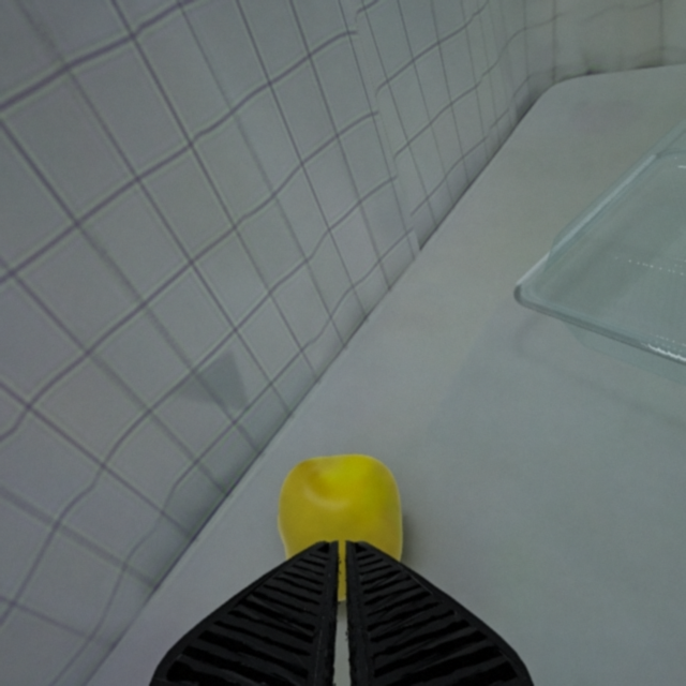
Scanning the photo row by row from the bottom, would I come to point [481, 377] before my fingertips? no
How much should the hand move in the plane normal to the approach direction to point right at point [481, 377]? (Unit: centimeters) right 11.0 and down 3.7
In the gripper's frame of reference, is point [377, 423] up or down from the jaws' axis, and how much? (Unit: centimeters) down 7.3
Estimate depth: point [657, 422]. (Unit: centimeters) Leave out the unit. 31.2
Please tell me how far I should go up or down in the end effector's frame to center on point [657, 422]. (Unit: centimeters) down 4.2
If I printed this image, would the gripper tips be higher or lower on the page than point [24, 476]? lower
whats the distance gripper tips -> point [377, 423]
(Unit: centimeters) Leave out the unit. 26.5
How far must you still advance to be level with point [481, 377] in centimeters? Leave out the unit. 25.9
